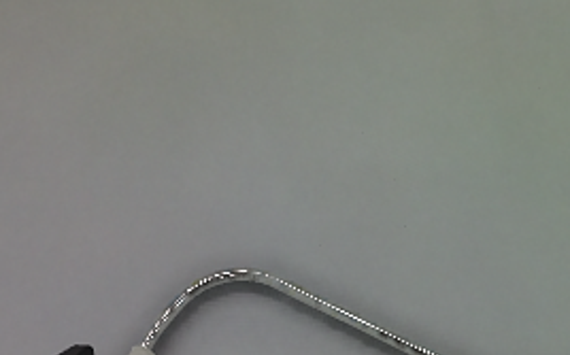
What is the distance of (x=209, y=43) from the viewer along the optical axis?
1.067 ft

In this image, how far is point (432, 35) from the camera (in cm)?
31.6

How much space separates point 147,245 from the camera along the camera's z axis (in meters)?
0.251

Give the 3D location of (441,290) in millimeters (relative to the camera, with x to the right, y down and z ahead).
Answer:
(54, 38, 227)

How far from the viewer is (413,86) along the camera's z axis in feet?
0.963

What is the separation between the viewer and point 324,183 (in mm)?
262

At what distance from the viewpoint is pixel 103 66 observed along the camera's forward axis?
32.0 cm

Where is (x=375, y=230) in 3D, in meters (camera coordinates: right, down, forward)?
(0.034, 0.019, 0.245)

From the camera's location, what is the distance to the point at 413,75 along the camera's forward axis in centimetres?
29.8

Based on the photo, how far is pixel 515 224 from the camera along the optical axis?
0.241 meters

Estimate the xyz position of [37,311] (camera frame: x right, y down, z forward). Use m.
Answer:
(-0.082, 0.045, 0.238)

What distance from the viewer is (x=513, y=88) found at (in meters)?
0.287
